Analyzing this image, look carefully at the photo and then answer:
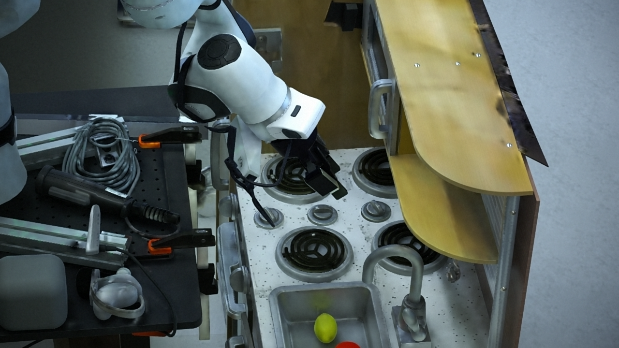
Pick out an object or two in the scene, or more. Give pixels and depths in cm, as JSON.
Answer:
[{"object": "oven knob", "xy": [235, 283], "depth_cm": 363.5}, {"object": "tap lever", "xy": [408, 314], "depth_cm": 337.2}, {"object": "black cylinder", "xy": [54, 181], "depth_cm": 345.0}, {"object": "tap spout", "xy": [415, 297], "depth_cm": 341.3}, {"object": "grey cable", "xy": [73, 160], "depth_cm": 351.1}]

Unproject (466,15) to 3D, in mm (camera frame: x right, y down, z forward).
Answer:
(259, -262, 3442)

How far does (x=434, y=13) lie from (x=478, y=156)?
1.207 ft

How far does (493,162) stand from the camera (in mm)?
3157

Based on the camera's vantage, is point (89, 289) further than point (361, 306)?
No

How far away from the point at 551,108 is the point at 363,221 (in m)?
1.286

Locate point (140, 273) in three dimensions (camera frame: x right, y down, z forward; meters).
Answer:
(-0.273, 0.160, 3.363)

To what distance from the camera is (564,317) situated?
14.203ft

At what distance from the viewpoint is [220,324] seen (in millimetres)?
4280

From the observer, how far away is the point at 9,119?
10.895 feet

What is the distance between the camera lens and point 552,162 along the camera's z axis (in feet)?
15.448

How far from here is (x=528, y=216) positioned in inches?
124.89

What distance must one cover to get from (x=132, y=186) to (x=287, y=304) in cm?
33.4

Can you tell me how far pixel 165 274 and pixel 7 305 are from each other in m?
0.282

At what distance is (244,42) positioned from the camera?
3150 mm

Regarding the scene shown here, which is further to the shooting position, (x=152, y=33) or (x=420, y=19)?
(x=152, y=33)

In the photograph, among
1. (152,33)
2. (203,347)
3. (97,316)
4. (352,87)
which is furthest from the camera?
(152,33)

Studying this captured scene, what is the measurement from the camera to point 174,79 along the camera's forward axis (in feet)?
10.522
